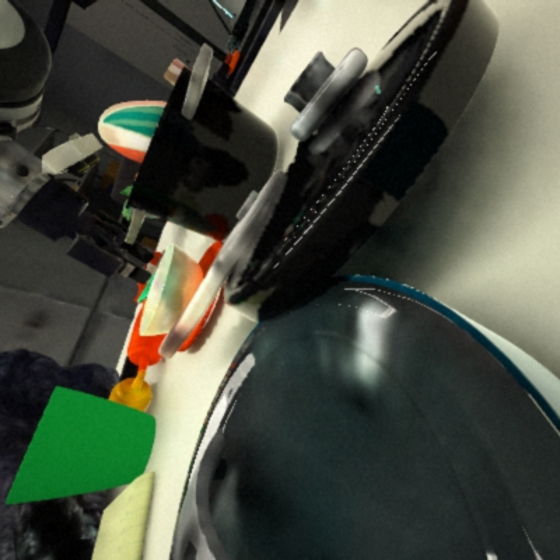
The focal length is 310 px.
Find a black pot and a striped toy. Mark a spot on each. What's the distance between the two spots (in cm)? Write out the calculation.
Black pot: pixel (193, 170), depth: about 20.2 cm
Striped toy: pixel (137, 123), depth: about 18.6 cm
Difference in the image plane: about 3.7 cm
Depth difference = 20.2 - 18.6 = 1.6 cm
Distance = sqrt(difference in the image plane^2 + depth difference^2) = sqrt(3.7^2 + 1.6^2) = 4.0 cm
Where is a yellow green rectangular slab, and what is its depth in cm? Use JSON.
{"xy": [130, 510], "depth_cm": 21.0}
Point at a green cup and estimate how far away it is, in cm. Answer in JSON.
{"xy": [104, 433], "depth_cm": 22.7}
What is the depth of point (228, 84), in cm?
67.9
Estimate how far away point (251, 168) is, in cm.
21.7
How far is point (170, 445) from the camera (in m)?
0.218
